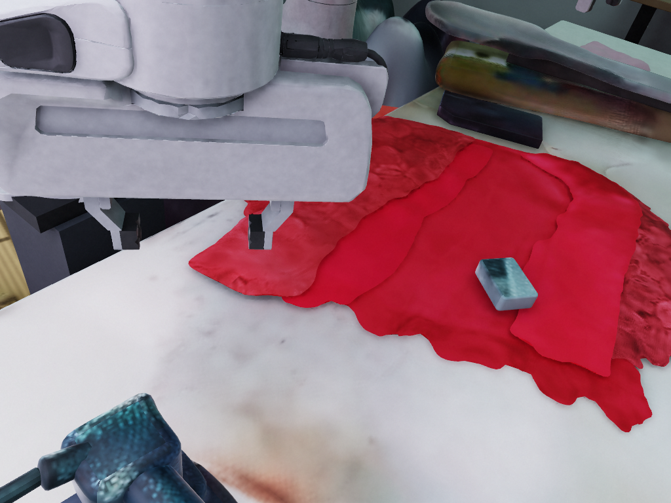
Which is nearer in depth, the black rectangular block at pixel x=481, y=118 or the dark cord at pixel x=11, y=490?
The dark cord is closest.
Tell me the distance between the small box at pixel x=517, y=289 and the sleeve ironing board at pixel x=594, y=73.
Straight line: 57.8 cm.
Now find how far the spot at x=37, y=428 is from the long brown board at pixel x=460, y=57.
Looks like 96.1 cm.
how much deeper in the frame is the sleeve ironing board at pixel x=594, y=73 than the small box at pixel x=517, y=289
It's 36.7 cm deeper.
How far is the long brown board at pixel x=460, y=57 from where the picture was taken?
It's about 105.6 cm away.
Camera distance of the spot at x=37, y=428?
Roughly 41.6 cm.
